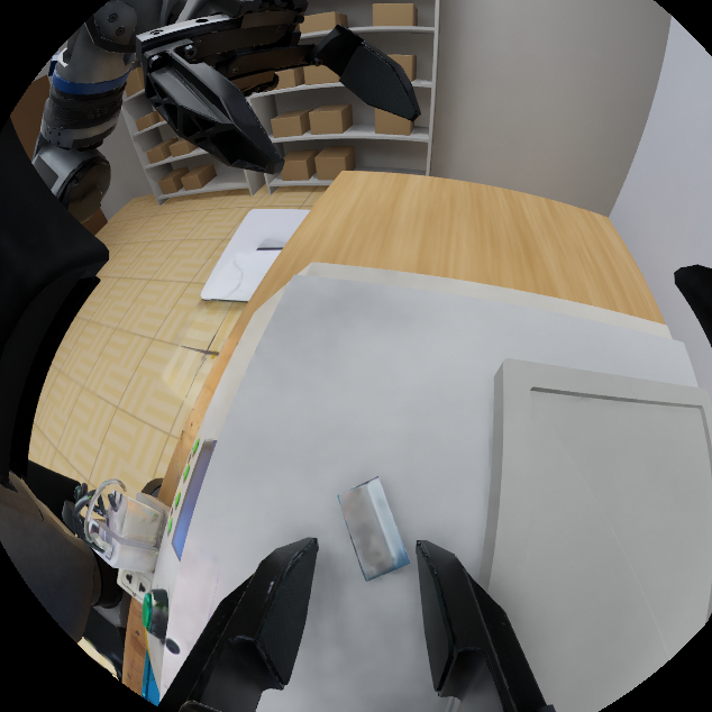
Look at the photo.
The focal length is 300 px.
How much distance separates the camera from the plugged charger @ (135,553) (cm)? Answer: 14.5 cm
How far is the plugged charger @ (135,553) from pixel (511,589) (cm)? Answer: 23.9 cm
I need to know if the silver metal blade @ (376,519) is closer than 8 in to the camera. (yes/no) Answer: Yes
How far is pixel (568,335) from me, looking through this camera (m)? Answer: 0.141 m
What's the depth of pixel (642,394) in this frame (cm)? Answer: 9.3 cm
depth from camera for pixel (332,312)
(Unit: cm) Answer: 16.3 cm
